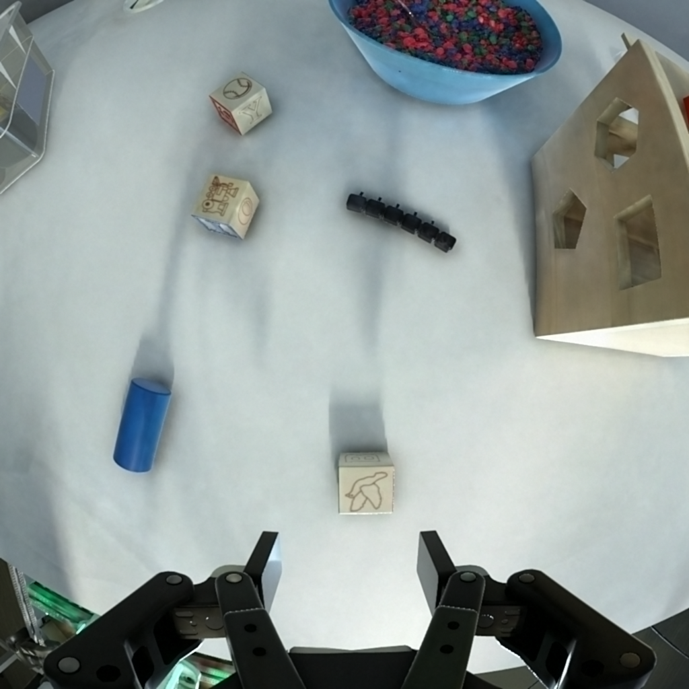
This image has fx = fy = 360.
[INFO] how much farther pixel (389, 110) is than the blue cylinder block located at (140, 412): 3.6 cm
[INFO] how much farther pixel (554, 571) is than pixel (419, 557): 8.2 cm
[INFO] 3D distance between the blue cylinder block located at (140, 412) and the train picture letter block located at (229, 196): 14.2 cm
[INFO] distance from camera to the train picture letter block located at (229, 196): 19.6 cm
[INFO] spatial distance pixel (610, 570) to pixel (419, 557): 24.6 cm
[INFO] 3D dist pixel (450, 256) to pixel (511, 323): 6.1 cm
